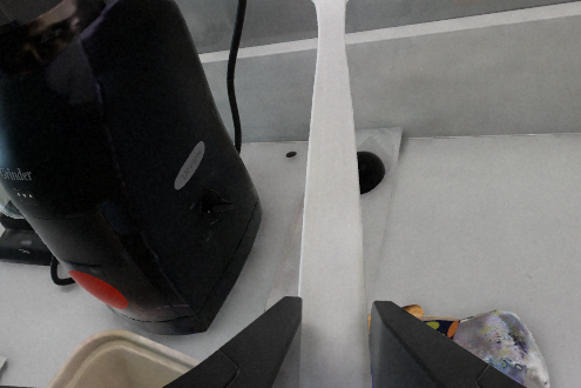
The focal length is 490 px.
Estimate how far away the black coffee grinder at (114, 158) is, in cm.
33.8
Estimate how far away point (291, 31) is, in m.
0.442
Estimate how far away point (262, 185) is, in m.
0.495
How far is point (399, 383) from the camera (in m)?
0.084
